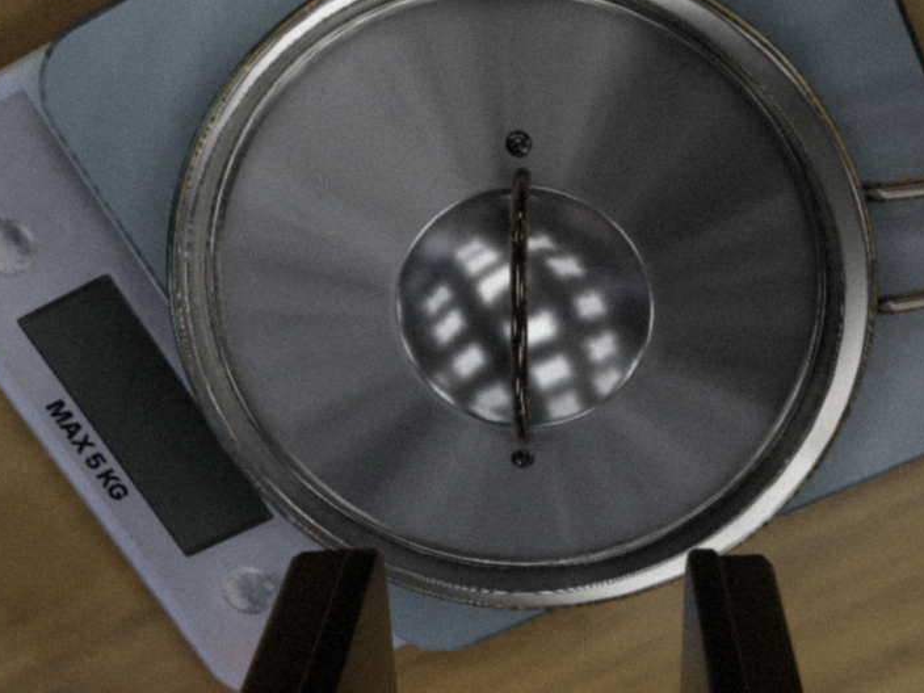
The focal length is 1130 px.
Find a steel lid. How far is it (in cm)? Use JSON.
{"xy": [505, 273], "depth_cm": 19.9}
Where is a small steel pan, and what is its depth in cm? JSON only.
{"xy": [907, 193], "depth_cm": 18.8}
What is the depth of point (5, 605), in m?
0.282
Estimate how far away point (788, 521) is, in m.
0.270
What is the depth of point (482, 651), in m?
0.284
